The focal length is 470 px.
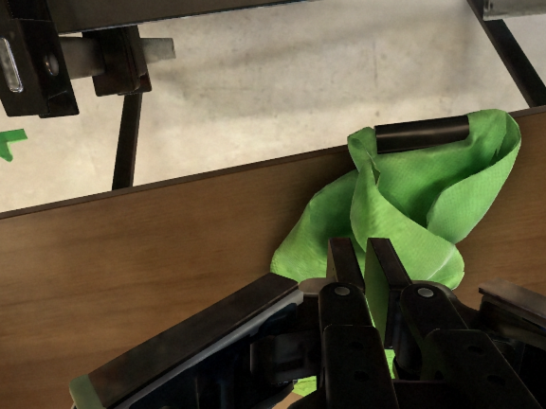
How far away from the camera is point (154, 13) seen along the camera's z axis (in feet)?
0.657

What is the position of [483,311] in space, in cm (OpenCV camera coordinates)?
(5.2, 2.7, 11.6)

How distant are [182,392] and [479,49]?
990 mm

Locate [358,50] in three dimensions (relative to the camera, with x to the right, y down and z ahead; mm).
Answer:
(169, -304, 925)

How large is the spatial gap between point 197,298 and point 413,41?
789mm

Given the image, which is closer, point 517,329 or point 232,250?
point 517,329

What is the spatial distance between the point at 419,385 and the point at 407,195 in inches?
7.10

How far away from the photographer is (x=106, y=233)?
29.2 cm

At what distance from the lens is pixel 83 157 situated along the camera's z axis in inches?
39.97

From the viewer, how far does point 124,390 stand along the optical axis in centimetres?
8.1

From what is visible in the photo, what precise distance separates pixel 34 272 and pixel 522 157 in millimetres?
307

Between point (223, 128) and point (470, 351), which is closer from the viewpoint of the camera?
point (470, 351)

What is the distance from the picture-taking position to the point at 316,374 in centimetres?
12.3

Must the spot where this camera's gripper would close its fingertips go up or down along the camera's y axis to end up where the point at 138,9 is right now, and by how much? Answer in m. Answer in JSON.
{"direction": "up", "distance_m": 0.104}

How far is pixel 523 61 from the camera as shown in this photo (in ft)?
2.456

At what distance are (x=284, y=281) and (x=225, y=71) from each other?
88.1 centimetres

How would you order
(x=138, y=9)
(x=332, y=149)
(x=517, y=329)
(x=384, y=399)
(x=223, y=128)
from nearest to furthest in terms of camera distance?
(x=384, y=399), (x=517, y=329), (x=138, y=9), (x=332, y=149), (x=223, y=128)

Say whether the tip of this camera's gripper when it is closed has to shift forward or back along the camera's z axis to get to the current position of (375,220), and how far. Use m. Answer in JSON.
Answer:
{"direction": "forward", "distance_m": 0.035}

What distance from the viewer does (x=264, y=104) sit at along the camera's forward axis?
966 mm

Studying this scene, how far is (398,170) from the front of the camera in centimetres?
25.5

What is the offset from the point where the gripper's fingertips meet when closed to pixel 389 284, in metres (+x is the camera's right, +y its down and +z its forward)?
(0.003, 0.001, -0.037)

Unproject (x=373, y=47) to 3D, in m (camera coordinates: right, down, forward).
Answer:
(0.198, -0.308, 0.923)

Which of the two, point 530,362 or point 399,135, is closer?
point 530,362

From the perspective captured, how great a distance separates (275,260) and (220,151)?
73.9 centimetres

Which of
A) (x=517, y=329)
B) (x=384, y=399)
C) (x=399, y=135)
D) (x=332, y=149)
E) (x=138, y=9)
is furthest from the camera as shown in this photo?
(x=332, y=149)

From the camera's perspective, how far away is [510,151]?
24.1 cm

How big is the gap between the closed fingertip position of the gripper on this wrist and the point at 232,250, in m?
0.136
